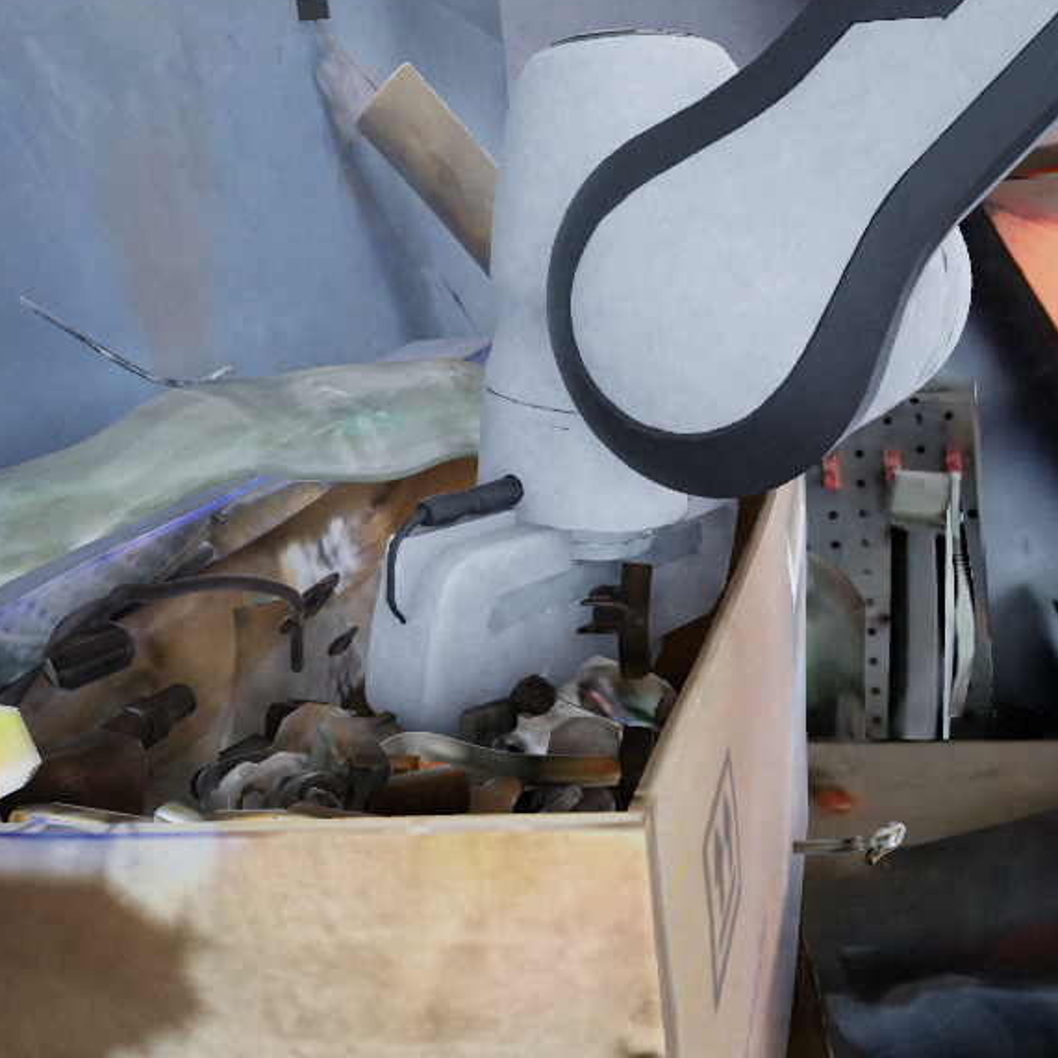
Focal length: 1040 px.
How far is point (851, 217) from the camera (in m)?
0.247
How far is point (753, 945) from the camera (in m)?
0.359
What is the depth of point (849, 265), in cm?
24.9
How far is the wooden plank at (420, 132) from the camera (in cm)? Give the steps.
True size ≈ 6.0 cm
Edges: (387, 162), (448, 108)
Size in the image = √((448 − 387)² + (162 − 108)²) = 81 px
Depth = focal length × true size ÷ size in the image = 1040 × 6.0 ÷ 81 = 77.0 cm
